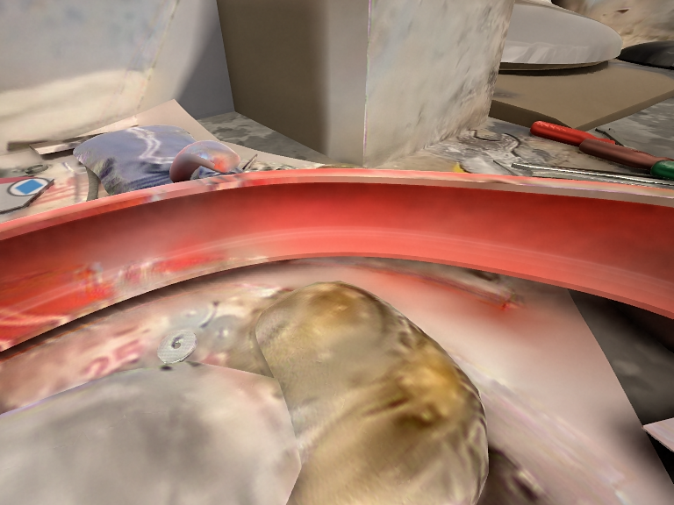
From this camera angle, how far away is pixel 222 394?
0.132m

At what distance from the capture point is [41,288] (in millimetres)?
169

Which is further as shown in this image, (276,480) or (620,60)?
(620,60)

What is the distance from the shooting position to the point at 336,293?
0.173 meters

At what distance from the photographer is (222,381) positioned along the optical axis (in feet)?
0.457

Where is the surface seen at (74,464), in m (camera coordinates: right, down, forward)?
(-0.081, 0.065, 0.096)

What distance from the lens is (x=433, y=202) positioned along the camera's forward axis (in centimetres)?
18.6

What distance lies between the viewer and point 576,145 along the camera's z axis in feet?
1.222

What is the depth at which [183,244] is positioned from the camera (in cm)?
19.2

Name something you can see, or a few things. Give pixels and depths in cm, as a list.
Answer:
- red screwdriver [546,128]: 38.5 cm
- steel washer [178,356]: 16.2 cm
- red curved fender [122,229]: 17.7 cm

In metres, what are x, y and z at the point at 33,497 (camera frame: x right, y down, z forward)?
(-0.085, 0.069, 0.087)

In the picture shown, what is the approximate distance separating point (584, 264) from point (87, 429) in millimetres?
228

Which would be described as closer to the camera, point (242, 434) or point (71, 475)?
point (71, 475)

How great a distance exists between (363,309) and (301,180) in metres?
0.075

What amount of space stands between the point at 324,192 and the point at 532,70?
0.627 m

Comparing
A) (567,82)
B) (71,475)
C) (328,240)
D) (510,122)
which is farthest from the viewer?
(567,82)

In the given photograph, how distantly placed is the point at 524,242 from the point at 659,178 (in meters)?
0.243

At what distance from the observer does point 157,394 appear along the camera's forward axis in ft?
0.395
